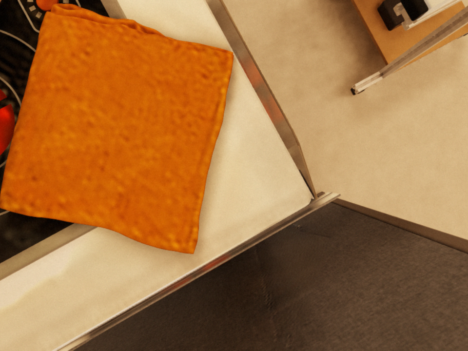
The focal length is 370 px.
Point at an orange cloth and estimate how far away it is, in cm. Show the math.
Pixel: (144, 178)
Opposite edges: (95, 226), (145, 26)
Apparent size = sqrt((145 - 95)**2 + (226 - 26)**2) = 206 px
Real size ~ 11.0 cm
Depth = focal length * real size / apparent size = 370 * 11.0 / 206 = 19.8 cm
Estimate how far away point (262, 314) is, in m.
0.449
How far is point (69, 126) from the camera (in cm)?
19.4
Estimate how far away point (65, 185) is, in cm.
19.4
